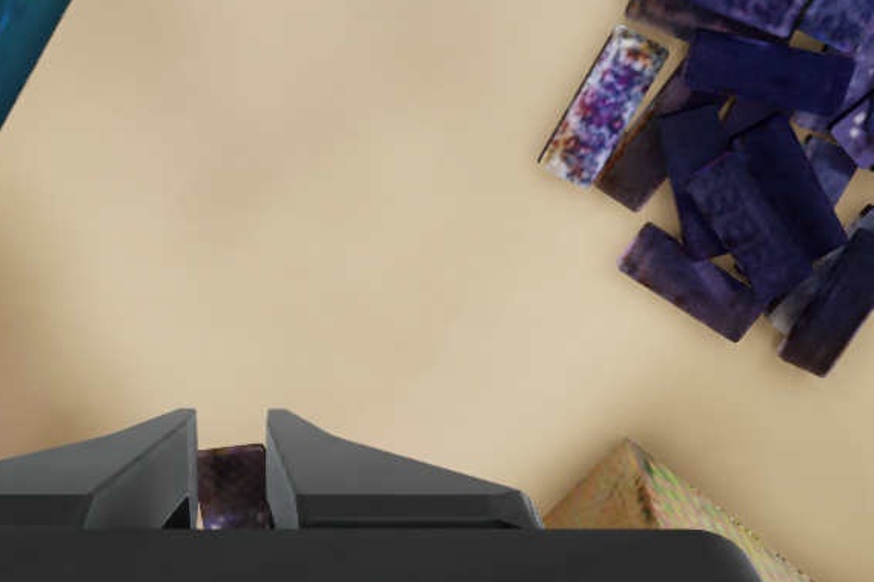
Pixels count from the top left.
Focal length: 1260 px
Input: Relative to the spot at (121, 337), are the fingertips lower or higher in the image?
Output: lower
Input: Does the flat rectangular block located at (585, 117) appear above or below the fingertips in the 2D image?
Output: above
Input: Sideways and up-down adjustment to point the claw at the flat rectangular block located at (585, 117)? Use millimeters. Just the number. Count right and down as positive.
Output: [59, -35]
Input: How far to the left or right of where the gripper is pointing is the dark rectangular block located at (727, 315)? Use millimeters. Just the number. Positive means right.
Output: 88
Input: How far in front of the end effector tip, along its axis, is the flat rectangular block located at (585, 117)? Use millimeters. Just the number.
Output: 56
